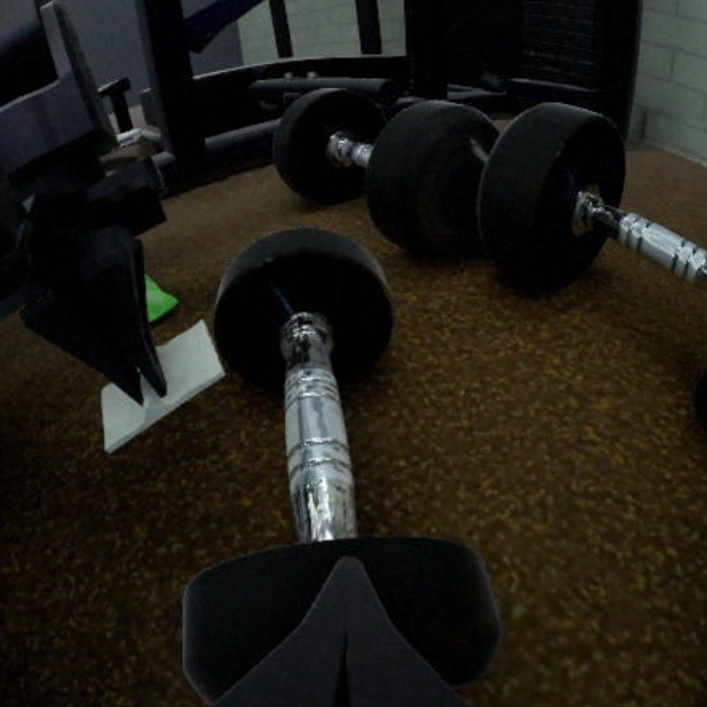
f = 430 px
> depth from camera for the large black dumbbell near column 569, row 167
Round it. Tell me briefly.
It's about 28 centimetres away.
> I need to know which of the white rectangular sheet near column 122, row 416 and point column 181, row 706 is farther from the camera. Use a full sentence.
The white rectangular sheet near column 122, row 416 is more distant.
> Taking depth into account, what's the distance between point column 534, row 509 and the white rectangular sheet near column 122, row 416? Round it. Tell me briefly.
The distance is about 23 centimetres.
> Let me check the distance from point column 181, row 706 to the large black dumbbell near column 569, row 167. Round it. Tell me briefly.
Estimated: 41 centimetres.
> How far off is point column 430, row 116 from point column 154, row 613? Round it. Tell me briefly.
They're about 39 centimetres apart.
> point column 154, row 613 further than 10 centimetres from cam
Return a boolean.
True
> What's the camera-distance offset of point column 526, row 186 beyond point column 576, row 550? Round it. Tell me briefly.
8 centimetres more distance.
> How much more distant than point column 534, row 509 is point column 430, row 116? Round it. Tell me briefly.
About 10 centimetres further away.
